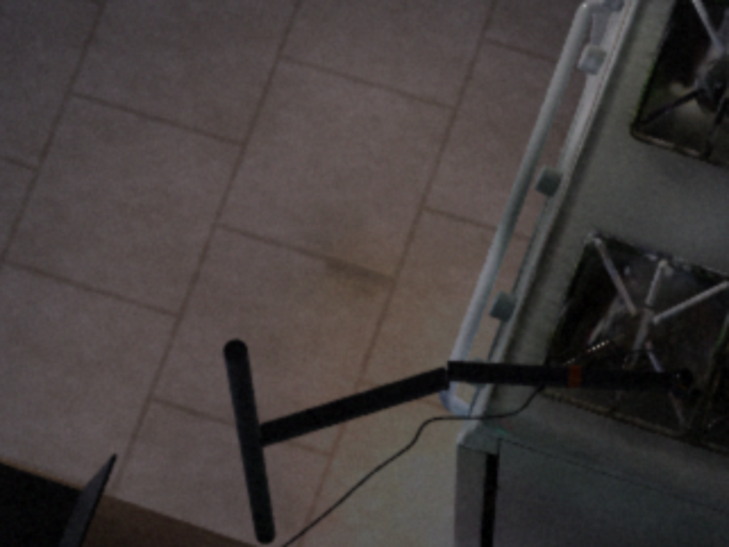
1. is the camera less than 3 metres away from the spot at x=44, y=534
no
2. Estimate depth: the spot at x=491, y=500.
Roughly 4.77 metres from the viewpoint.
3. The spot at x=641, y=384 is how far from the camera?
Estimated at 4.19 metres.
4. distance from camera to the spot at x=46, y=484?
4.61 metres or so.
5. how far away is the spot at x=716, y=69 from the camera in this shot
The camera is 4.63 metres from the spot at x=716, y=69.
